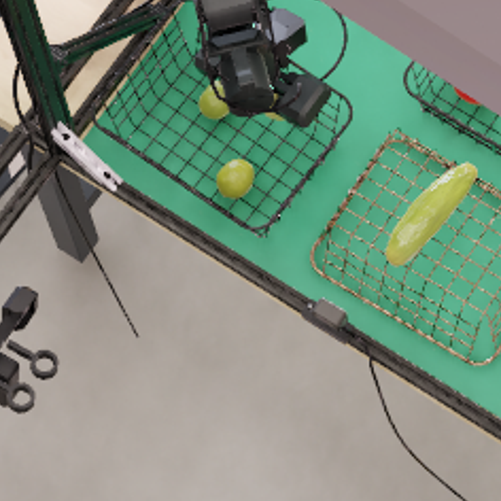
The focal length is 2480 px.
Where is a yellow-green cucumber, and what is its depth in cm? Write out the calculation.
Position in the image: (444, 202)
Edges: (389, 262), (468, 163)
Apparent size = sqrt((468 - 389)**2 + (262 - 163)**2) = 127 px
Physical size ~ 16.5 cm
Distance = focal length * physical size / apparent size = 2480 * 16.5 / 127 = 322.2 cm
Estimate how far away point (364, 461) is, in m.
3.974
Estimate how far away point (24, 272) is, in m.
4.042
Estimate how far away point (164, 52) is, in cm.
336.0
